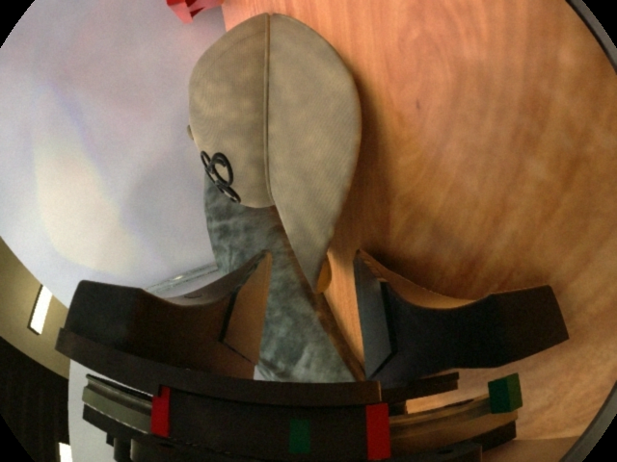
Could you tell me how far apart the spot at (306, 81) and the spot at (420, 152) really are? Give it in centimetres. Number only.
6.3

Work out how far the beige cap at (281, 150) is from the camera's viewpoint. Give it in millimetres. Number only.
119

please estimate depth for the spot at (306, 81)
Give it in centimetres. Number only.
9.7

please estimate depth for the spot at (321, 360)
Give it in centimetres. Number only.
25.2

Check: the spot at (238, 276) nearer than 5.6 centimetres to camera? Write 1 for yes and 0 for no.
0

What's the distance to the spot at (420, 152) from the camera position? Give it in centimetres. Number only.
6.8

